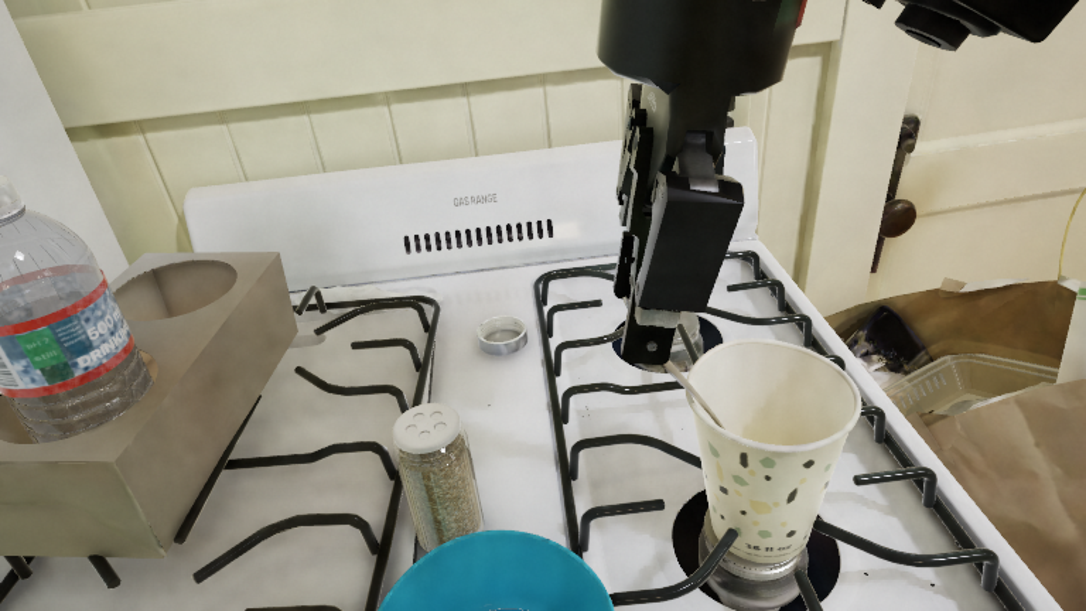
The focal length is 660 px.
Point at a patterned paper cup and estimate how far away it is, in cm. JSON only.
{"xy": [751, 467], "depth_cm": 34.0}
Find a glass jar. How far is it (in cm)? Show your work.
Pixel: (433, 481)
Edge pixels: (406, 497), (476, 478)
Size in pixels = √((476 − 406)² + (497 − 478)²) = 73 px
True size ≈ 4.2 cm
Depth = focal length × true size / size in pixels = 660 × 4.2 / 73 = 38.0 cm
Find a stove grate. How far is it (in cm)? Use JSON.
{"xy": [596, 512], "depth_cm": 39.1}
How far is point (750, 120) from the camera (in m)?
0.755
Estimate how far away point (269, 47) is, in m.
0.632
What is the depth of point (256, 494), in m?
0.444
